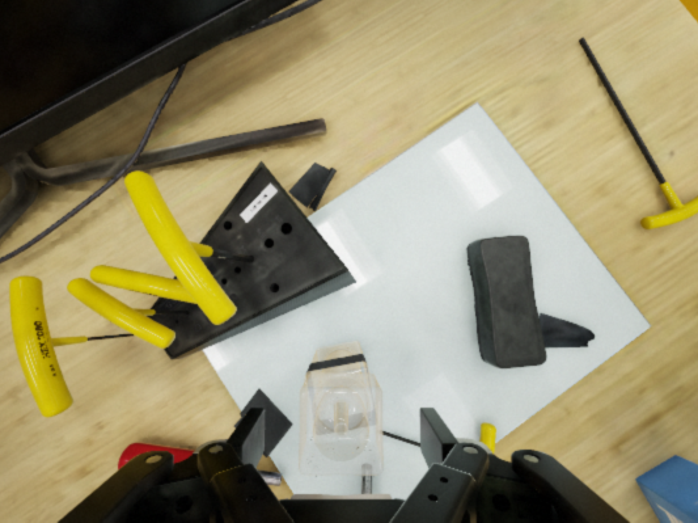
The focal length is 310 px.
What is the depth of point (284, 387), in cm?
31.4
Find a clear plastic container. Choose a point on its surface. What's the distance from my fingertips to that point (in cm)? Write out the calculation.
Where the fingertips would meet: pixel (342, 421), depth ≈ 16.3 cm
Clear plastic container: pixel (341, 382), depth ≈ 18.1 cm
Ahead = object depth - fingertip depth = 18.1 - 16.3 = 1.8 cm
Right of the fingertips ≈ -0.1 cm
Down from the fingertips ≈ -1.3 cm
Distance = √(ahead² + right² + down²) = √(1.8² + (-0.1)² + (-1.3)²) = 2.2 cm
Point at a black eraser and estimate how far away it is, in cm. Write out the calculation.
Position in the image: (502, 311)
Edges: (494, 237), (515, 368)
Apparent span = √((515 - 494)² + (368 - 237)²) = 133 px
Physical span ≈ 12.5 cm
Depth = focal length × physical span / apparent span = 310 × 12.5 / 133 = 29.1 cm
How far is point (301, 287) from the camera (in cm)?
28.4
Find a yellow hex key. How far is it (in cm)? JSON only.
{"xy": [139, 186], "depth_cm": 17.4}
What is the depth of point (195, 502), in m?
0.10
